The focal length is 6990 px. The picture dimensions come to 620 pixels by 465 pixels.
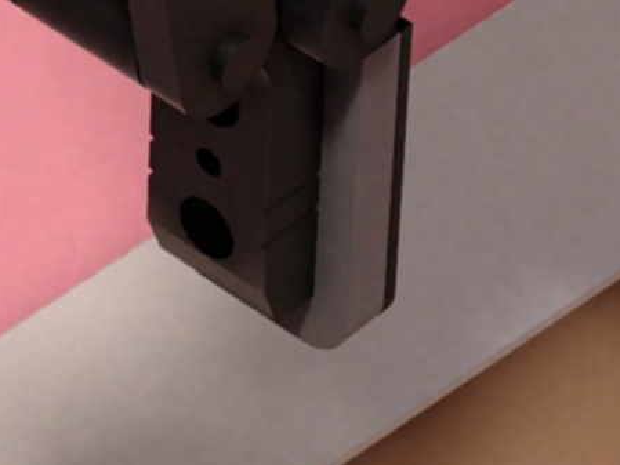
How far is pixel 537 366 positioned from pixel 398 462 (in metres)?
0.020

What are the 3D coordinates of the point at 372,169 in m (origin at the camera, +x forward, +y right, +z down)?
(0.612, 0.005, -0.006)

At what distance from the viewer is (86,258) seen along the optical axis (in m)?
0.773

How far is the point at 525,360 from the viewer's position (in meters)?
0.744

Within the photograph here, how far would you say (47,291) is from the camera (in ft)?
2.528

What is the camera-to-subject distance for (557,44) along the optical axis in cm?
77.2

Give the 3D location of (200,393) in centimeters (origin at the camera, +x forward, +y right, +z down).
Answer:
(74.2, -1.2, 1.7)

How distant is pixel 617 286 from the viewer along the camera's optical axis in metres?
0.751

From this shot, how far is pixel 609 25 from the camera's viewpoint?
0.773 m

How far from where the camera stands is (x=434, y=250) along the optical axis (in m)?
0.753

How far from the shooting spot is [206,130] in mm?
609

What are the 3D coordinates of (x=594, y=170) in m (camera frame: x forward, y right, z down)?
(0.759, 0.031, -0.007)

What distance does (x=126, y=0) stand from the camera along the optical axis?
0.578 m

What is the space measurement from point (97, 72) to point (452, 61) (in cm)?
4.4
